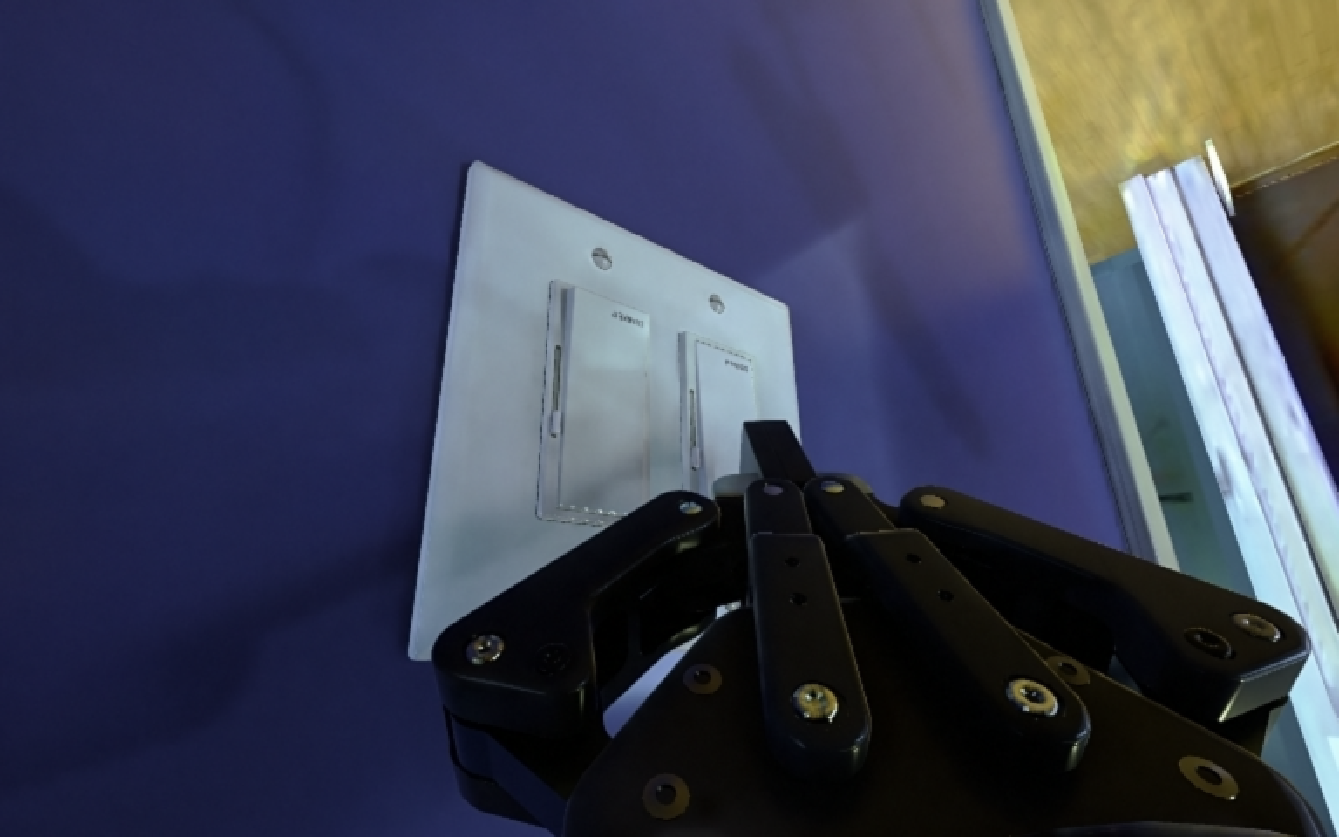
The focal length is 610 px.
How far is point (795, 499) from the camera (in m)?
0.120
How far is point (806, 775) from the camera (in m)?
0.066
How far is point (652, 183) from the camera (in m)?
0.214
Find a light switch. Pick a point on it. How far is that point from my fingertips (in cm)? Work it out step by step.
Where the fingertips would meet: at (762, 452), depth ≈ 17.0 cm
Light switch: at (600, 462), depth ≈ 15.7 cm
Ahead = object depth − fingertip depth = 15.7 − 17.0 = -1.3 cm
Right of the fingertips ≈ -4.4 cm
Down from the fingertips ≈ 0.2 cm
Distance = √(ahead² + right² + down²) = √((-1.3)² + (-4.4)² + 0.2²) = 4.6 cm
